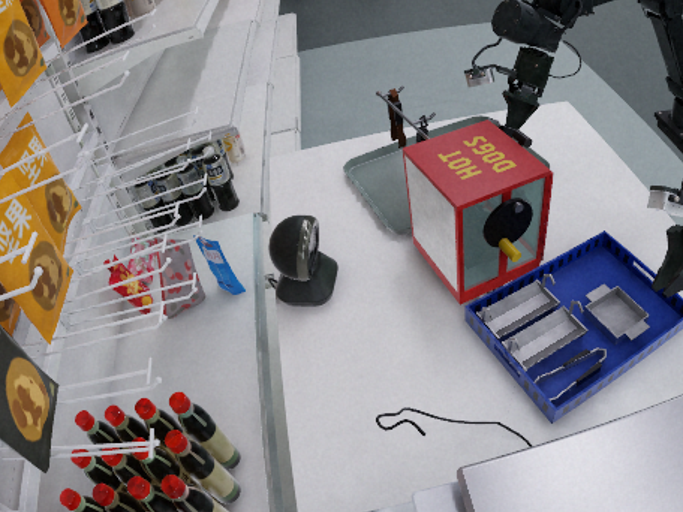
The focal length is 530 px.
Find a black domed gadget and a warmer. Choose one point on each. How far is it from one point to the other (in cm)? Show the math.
Black domed gadget: at (312, 283), depth ~ 78.8 cm
Warmer: at (483, 213), depth ~ 67.6 cm
Difference across the image ~ 25.9 cm
Depth difference = 78.8 - 67.6 = 11.2 cm
Total distance = sqrt(difference across the image**2 + depth difference**2) = sqrt(25.9**2 + 11.2**2) = 28.2 cm
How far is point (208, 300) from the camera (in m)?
1.19
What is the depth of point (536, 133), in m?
1.08
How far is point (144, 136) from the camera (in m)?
1.29
